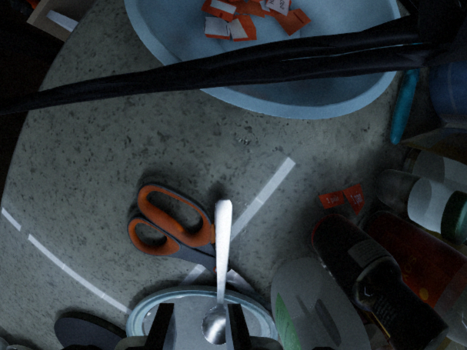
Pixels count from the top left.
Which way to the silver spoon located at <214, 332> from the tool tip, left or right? right
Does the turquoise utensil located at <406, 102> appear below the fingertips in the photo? no
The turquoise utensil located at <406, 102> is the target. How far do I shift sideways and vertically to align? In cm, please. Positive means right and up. [+21.5, +15.7]
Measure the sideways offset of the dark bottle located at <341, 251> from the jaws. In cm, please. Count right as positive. +10.9
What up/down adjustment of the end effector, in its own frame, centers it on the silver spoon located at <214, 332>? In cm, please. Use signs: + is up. -10.9
